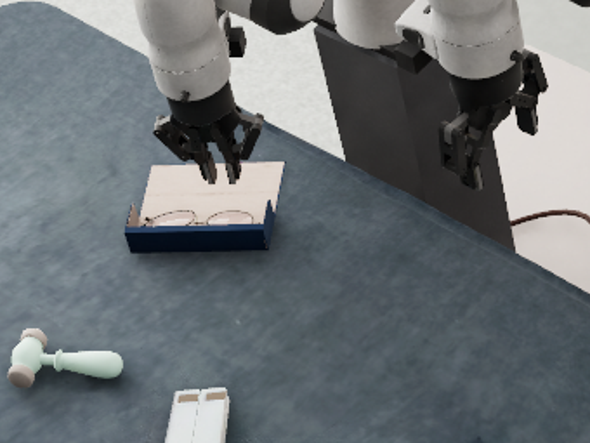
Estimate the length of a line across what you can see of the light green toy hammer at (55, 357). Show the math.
True size ≈ 12.8 cm
Edges: (12, 357), (121, 357)
Apparent size = 121 - 12 = 109 px
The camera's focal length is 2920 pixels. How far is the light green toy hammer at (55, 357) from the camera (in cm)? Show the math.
Depth = focal length · true size / apparent size = 2920 · 12.8 / 109 = 342.9 cm
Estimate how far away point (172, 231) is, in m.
3.46
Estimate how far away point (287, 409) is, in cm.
328.6
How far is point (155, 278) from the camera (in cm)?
346.7
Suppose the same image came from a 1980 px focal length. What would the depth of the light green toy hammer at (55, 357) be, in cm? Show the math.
Depth = focal length · true size / apparent size = 1980 · 12.8 / 109 = 232.5 cm
